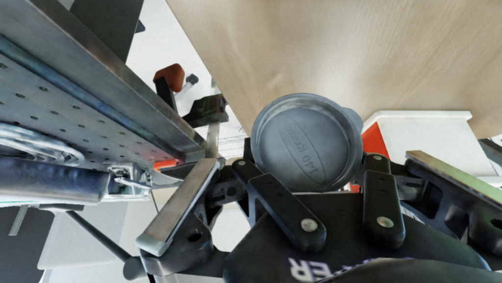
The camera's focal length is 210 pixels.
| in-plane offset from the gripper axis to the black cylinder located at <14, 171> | left: 27.3 cm and down: 4.4 cm |
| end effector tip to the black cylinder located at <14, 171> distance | 27.8 cm |
